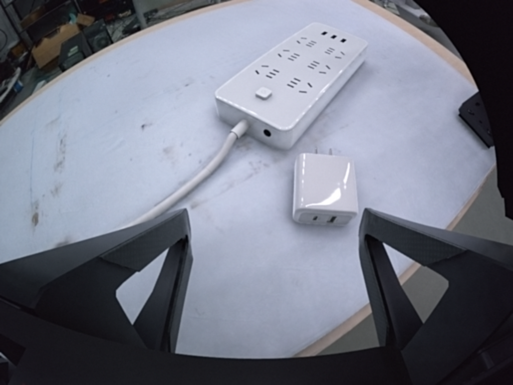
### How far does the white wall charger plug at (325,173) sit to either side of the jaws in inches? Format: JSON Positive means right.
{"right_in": 1.7}

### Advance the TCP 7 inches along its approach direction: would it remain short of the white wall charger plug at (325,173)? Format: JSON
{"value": false}

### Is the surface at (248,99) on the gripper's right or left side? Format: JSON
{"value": "left"}

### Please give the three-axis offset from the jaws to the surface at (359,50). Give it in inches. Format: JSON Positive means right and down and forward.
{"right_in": 4.7, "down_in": -3.8, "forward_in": 8.9}

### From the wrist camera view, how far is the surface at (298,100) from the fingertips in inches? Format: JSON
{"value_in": 6.0}

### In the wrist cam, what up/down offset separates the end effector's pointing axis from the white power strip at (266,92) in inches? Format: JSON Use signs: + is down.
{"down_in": -1.6}

